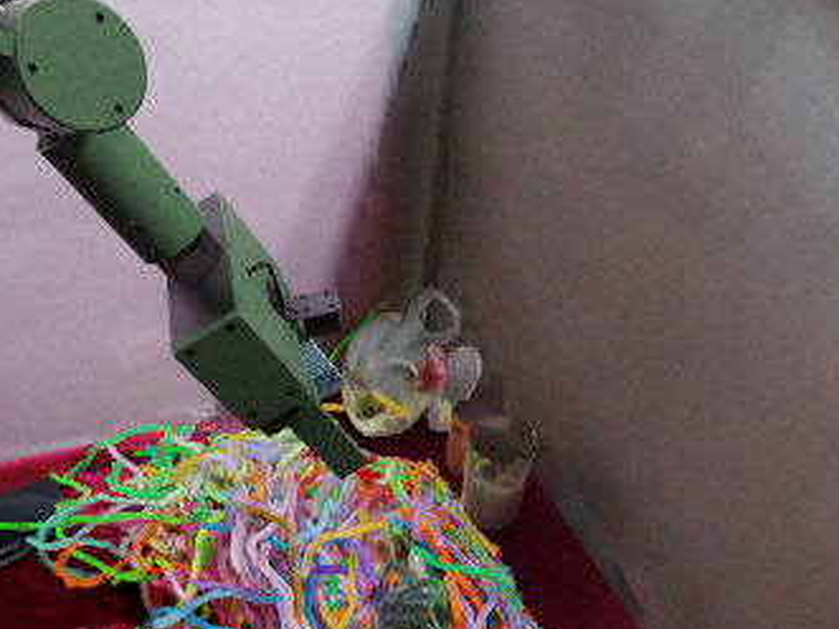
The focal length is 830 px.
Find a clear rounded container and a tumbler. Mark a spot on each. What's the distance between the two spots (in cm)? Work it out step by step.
Clear rounded container: at (384, 356), depth ≈ 91.7 cm
Tumbler: at (503, 483), depth ≈ 83.6 cm
Gap in the image plane ≈ 18.7 cm
Depth gap = 91.7 − 83.6 = 8.1 cm
Straight-line distance = √(gap in the image plane² + depth gap²) = √(18.7² + 8.1²) = 20.4 cm
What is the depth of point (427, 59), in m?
0.815
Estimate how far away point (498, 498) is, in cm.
85.3
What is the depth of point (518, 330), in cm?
89.1
